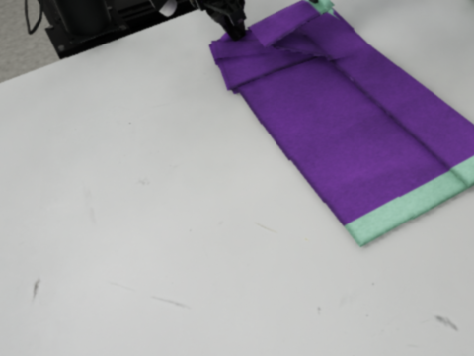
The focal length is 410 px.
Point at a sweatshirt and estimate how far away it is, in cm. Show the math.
Position in the image: (363, 142)
Opposite edges: (277, 11), (440, 204)
Size in the image = sqrt((440 - 277)^2 + (204 - 11)^2) = 253 px
True size ≈ 33.0 cm
Distance = focal length * true size / size in the image = 410 * 33.0 / 253 = 53.5 cm
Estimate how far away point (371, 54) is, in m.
0.608
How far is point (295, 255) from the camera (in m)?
0.415
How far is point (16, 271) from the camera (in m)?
0.415
